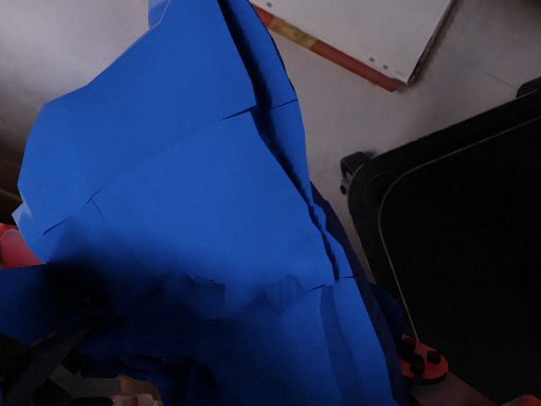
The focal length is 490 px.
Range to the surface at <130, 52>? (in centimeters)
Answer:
12.3 centimetres
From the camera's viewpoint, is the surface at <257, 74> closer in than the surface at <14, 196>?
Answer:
yep
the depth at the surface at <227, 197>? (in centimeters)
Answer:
11.6 centimetres
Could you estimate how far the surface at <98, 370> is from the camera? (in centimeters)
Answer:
15.3 centimetres
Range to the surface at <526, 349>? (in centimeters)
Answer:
81.6 centimetres
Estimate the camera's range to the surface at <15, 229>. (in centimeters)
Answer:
62.0 centimetres
